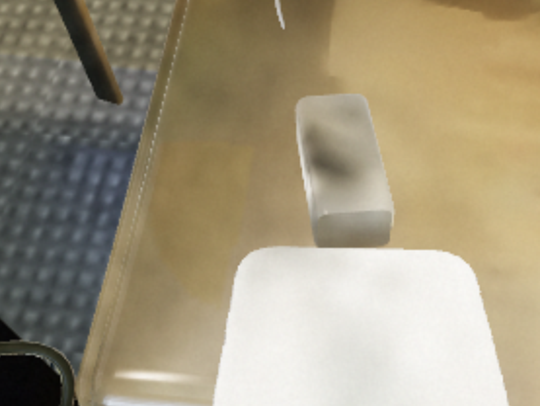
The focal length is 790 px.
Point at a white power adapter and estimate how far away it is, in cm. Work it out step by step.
Position in the image: (361, 391)
Edge pixels: (226, 326), (487, 317)
Span in the image = sqrt((487 - 226)^2 + (326 - 317)^2) = 261 px
Physical span: about 6.6 cm
Distance = focal length * physical span / span in the image = 790 * 6.6 / 261 = 20.0 cm
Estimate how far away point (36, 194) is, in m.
0.96
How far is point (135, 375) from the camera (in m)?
0.41
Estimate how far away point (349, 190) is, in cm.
23.4
